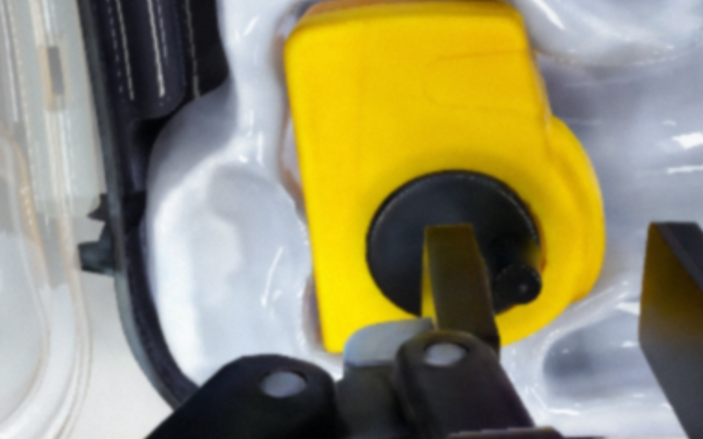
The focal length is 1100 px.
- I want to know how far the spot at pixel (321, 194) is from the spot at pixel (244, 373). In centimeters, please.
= 7.4
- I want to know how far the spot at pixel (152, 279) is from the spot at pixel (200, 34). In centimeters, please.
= 5.2
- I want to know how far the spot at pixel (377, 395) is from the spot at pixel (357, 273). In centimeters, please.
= 7.2
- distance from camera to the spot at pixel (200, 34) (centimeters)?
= 22.4
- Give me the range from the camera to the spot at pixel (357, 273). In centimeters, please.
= 19.7
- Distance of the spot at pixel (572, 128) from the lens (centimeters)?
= 22.2
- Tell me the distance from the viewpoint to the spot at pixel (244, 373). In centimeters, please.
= 12.1
